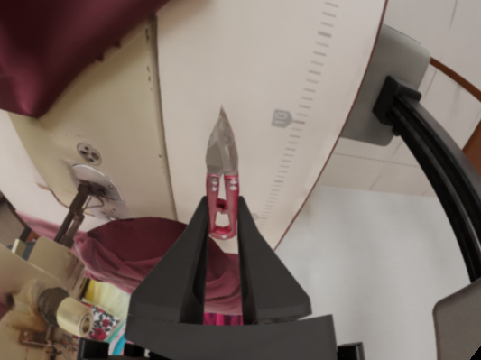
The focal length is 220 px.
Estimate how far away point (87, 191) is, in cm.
18.4
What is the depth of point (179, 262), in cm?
7.6
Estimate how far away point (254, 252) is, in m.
0.08
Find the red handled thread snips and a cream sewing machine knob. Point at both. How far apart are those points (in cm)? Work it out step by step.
Red handled thread snips: pixel (220, 136), depth ≈ 9.0 cm
Cream sewing machine knob: pixel (80, 324), depth ≈ 7.2 cm
Offset in the image plane ≈ 12.3 cm
Depth offset = 9.0 − 7.2 = 1.8 cm
Total distance = √(offset in the image plane² + depth offset²) = √(12.3² + 1.8²) = 12.4 cm
